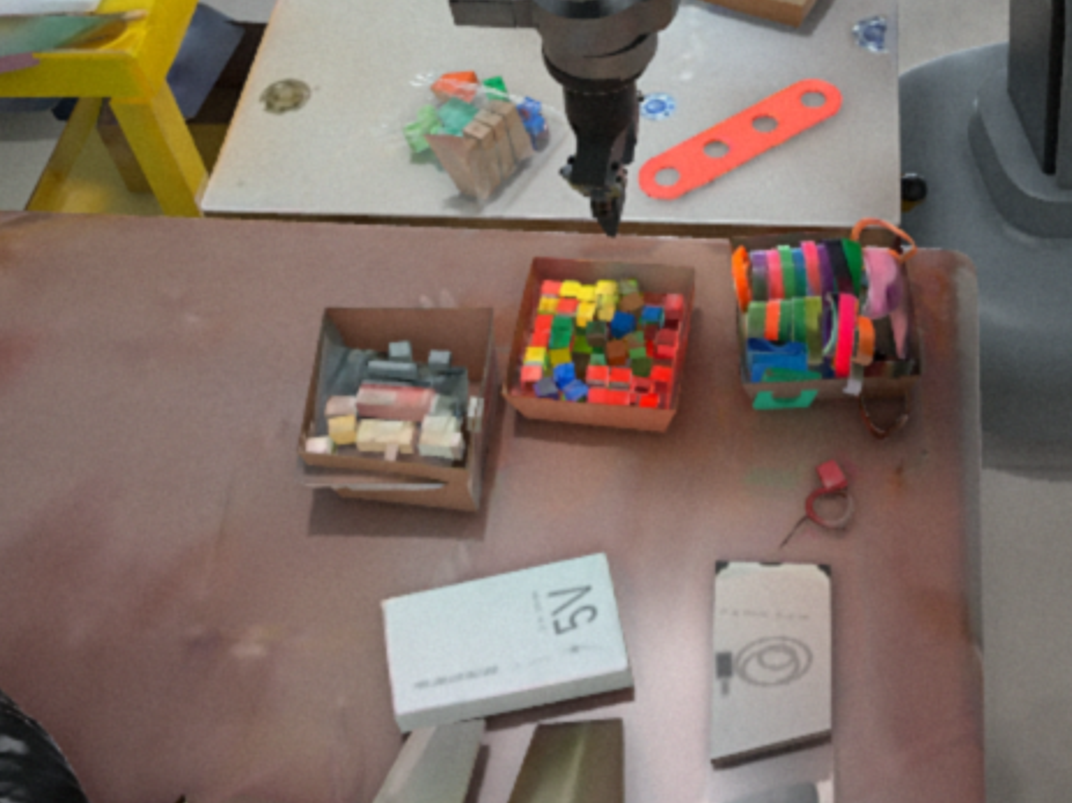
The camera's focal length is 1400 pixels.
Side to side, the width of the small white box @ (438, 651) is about 8.9 centimeters.
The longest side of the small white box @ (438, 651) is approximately 15.2 centimeters.
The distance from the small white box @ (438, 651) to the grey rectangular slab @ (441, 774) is 8.0 centimeters.
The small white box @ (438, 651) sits 90.5 centimeters from the camera.
